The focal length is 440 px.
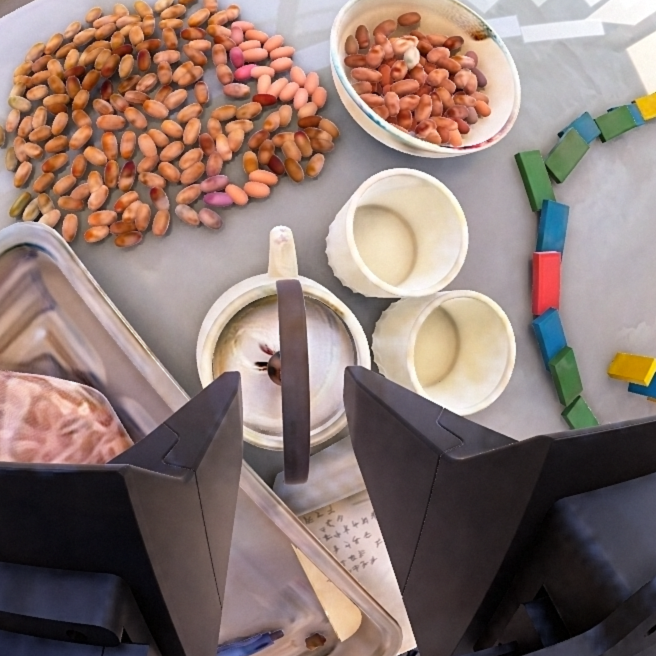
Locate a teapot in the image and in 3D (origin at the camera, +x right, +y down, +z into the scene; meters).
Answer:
(285,286), at (-0.015, -0.014, 0.150)

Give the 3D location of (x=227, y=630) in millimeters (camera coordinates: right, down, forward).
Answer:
(-70, 227, 267)

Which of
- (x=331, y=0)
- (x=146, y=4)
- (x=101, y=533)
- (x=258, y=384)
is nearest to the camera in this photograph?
(x=101, y=533)

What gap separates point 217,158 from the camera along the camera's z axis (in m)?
0.247

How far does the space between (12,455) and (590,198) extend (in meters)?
0.445

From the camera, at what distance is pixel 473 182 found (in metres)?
0.286

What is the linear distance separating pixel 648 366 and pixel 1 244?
444 millimetres

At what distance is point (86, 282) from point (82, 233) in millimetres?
56

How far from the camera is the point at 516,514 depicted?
0.146 ft

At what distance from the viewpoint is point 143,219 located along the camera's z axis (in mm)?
240

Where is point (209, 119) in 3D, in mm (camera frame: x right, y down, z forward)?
(-70, -132, 247)

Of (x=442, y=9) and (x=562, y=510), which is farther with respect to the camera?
(x=442, y=9)

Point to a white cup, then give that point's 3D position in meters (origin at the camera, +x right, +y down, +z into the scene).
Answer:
(408,237), at (0.052, -0.057, 0.273)

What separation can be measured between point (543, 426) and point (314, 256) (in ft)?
0.703

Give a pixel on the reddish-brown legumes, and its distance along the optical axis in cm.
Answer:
[431, 88], 24.6 cm

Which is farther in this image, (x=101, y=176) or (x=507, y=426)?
(x=507, y=426)

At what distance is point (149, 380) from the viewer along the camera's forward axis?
0.217 m

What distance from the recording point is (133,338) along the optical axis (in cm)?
21.3

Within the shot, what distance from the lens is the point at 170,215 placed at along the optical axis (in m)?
0.252

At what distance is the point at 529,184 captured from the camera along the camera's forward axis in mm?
287
